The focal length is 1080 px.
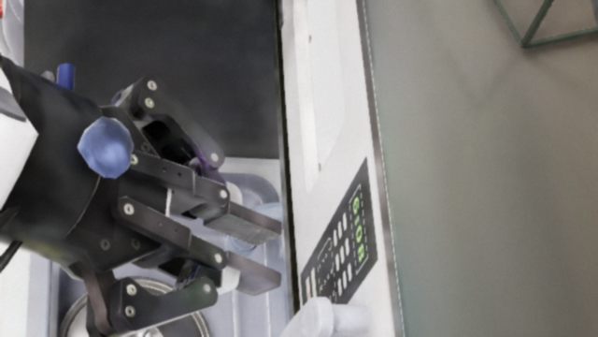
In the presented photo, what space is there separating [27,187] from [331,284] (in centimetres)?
15.5

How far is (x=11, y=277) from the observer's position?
772 mm

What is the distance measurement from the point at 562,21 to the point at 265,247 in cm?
37.8

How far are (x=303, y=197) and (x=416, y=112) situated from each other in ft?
0.454

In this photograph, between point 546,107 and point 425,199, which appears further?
point 546,107

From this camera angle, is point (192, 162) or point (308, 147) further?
point (308, 147)

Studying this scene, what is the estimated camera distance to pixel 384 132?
452mm

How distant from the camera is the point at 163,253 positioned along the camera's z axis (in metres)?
0.508

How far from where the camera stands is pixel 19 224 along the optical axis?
45.0cm

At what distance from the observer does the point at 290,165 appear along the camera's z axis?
2.035ft

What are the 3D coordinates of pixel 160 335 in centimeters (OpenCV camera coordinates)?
(-10.8, 13.0, 84.2)

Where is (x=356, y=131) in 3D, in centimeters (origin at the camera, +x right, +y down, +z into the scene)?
(2.6, -1.7, 48.6)

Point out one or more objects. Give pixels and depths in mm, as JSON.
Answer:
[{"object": "wire basket", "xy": [523, 43], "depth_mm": 482}]

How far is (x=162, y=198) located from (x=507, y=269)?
0.554 ft

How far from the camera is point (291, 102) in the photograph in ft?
2.051

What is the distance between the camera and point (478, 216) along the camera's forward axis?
442 millimetres

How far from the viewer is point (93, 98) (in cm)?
77.2

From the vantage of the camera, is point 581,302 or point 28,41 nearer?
point 581,302
